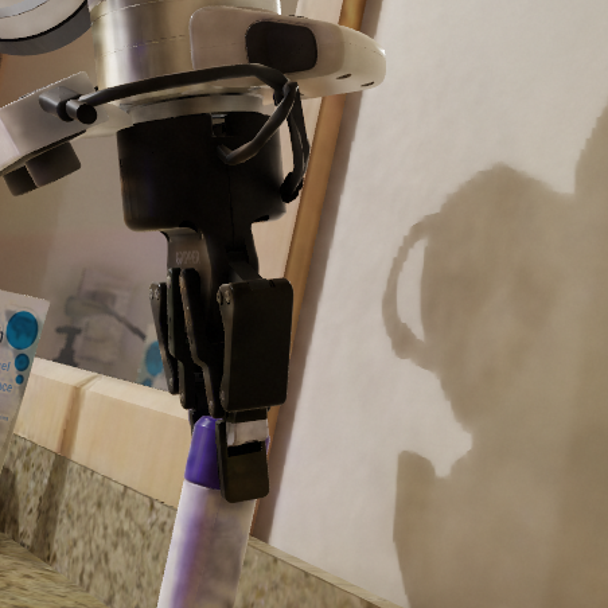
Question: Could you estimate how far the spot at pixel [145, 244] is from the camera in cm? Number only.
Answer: 87.0

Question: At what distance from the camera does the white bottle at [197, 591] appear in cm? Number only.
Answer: 51.3

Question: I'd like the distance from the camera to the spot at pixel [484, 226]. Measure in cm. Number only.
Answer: 54.8

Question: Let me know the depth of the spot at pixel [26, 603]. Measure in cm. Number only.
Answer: 71.8

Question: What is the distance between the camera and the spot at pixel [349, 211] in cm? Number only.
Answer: 65.0

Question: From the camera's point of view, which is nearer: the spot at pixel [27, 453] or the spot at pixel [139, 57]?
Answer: spot at pixel [139, 57]

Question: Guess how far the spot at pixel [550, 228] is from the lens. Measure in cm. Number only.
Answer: 51.0

